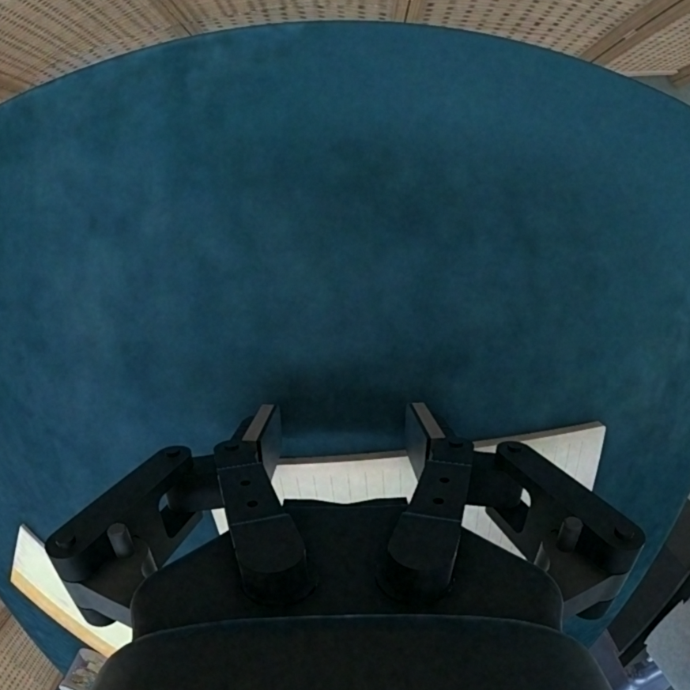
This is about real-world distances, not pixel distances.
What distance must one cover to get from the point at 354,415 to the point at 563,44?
3.241 feet

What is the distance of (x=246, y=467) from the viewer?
0.088 meters

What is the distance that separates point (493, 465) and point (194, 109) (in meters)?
0.182

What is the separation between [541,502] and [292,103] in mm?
166

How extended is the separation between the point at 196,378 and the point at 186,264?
52mm

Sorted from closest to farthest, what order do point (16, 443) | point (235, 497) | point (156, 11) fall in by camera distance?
1. point (235, 497)
2. point (16, 443)
3. point (156, 11)

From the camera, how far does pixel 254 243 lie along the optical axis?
0.475 ft

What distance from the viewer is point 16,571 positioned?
21.2 cm

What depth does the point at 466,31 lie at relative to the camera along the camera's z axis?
0.388 feet

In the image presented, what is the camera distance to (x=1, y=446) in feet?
0.584

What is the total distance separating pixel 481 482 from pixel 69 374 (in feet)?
0.666

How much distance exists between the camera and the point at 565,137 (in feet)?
0.422

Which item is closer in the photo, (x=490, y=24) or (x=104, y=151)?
(x=104, y=151)

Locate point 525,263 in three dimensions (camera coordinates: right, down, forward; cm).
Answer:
(7.8, -3.5, 14.4)

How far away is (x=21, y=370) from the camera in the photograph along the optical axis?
0.162 m

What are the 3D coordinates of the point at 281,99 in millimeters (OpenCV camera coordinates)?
(-26, -103, 130)

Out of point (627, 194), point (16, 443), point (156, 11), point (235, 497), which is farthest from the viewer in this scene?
point (156, 11)

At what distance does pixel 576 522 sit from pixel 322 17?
2.926 ft

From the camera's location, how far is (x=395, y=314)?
0.494 ft

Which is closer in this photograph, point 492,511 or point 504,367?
point 492,511

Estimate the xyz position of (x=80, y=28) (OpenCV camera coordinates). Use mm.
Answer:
(-570, -696, 440)

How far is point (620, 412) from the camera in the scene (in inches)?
6.28
